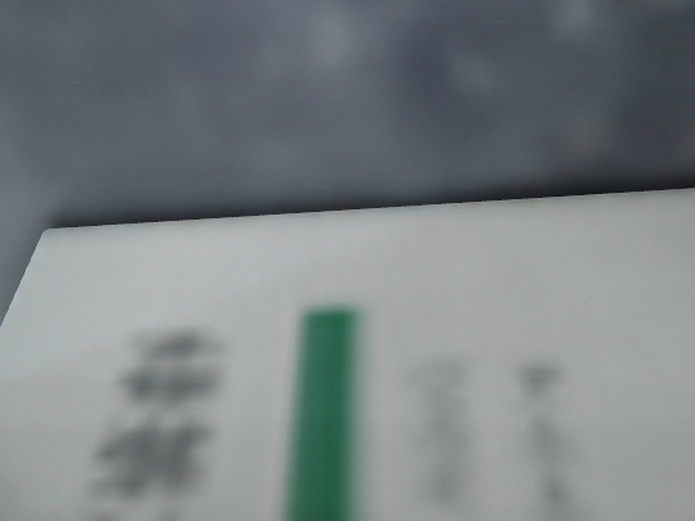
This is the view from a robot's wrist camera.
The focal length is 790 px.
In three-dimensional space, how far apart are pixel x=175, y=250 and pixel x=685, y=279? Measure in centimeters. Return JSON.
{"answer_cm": 5.0}
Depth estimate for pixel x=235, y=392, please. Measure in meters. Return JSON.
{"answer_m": 0.068}
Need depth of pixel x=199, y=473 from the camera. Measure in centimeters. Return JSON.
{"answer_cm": 6.3}
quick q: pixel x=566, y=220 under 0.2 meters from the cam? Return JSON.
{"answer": true}
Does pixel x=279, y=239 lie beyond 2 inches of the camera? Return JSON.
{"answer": true}
